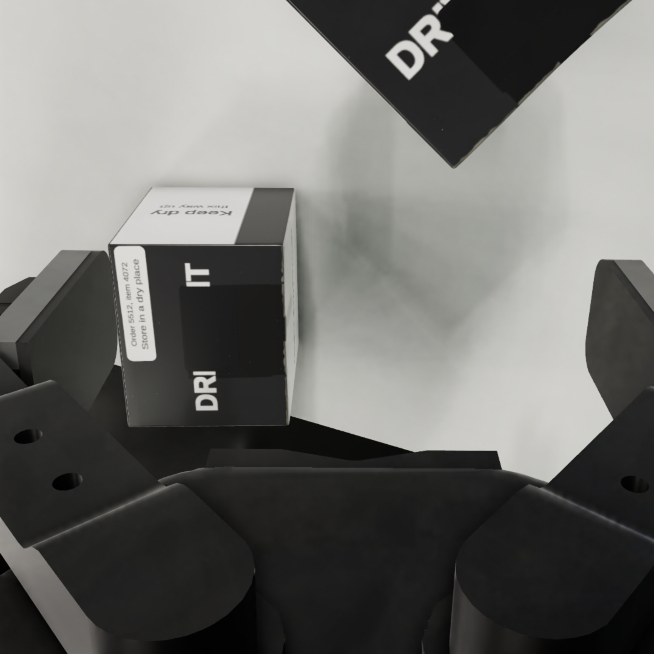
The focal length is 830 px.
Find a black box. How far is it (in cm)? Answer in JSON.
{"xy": [172, 313], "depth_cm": 22.9}
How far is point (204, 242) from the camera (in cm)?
22.3
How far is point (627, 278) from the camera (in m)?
0.14
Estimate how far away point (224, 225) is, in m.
0.24
